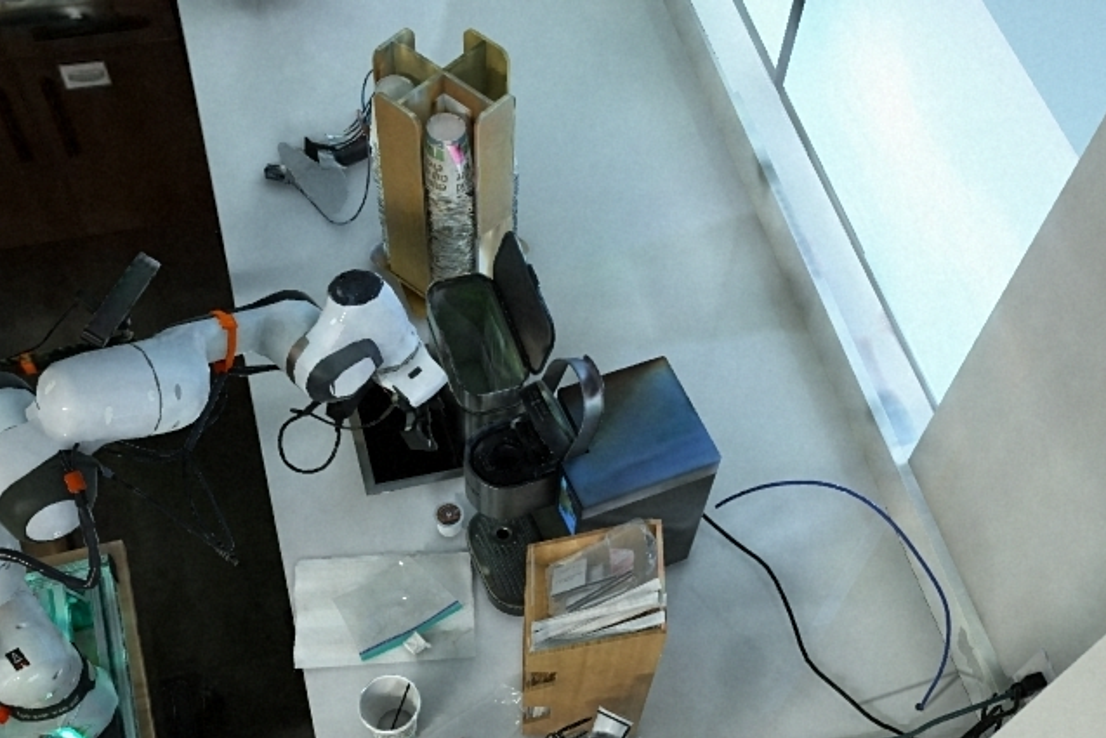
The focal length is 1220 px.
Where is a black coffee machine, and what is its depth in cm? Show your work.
Location: (599, 440)
Opposite edges: (489, 423), (716, 473)
Size in pixels = √((716 - 489)² + (473 - 423)²) = 232 px
Physical size ≈ 34.6 cm
Depth = focal length × physical size / size in pixels = 1220 × 34.6 / 232 = 181.9 cm
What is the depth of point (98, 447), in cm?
140.1
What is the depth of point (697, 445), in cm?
179.4
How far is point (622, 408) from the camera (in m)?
1.81
